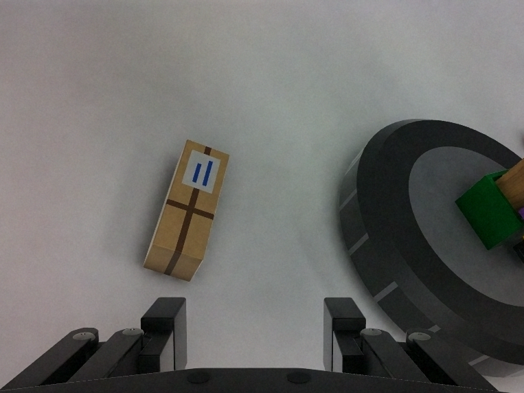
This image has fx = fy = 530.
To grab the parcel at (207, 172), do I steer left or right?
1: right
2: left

2

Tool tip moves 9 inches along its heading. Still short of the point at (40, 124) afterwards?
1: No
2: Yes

1

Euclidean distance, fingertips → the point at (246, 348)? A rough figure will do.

4 inches

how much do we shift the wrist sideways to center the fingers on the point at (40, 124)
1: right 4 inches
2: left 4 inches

2

